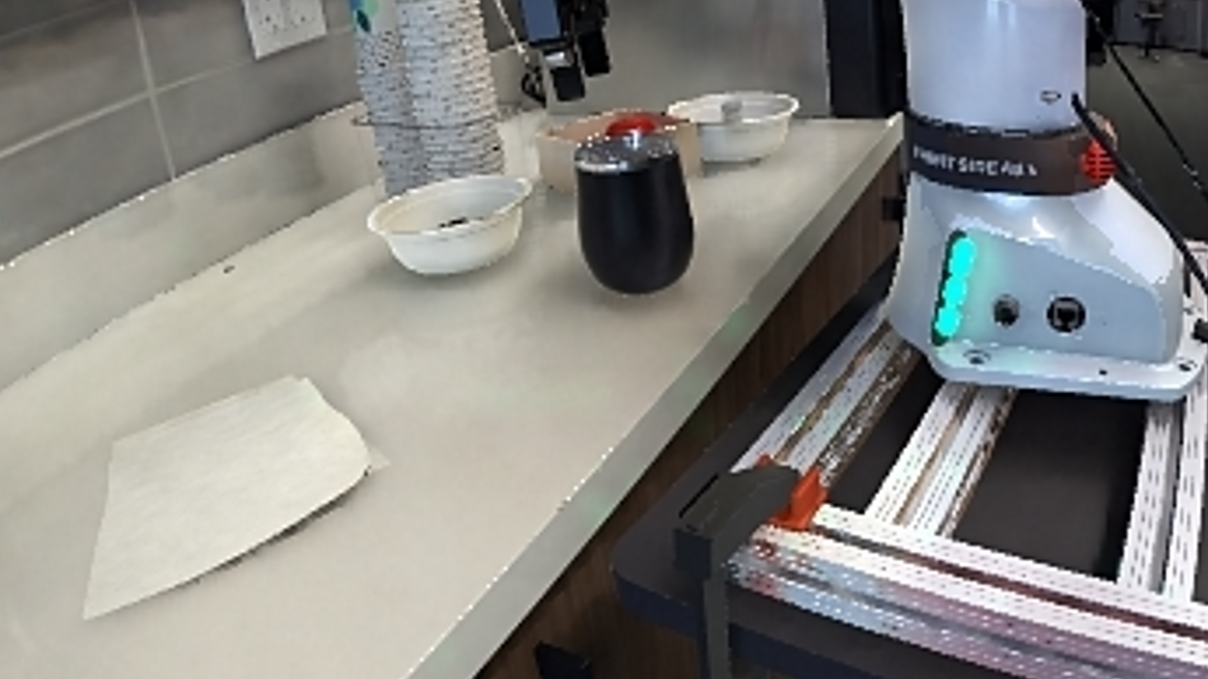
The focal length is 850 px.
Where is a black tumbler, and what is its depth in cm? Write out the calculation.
Pixel: (642, 215)
Opposite edges: (623, 161), (647, 297)
Apparent size = √((647 - 623)² + (297 - 161)²) = 138 px
True size ≈ 10.5 cm
Depth = focal length · true size / apparent size = 850 · 10.5 / 138 = 64.7 cm
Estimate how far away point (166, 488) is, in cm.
47.7
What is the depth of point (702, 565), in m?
0.339
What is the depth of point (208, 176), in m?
0.842
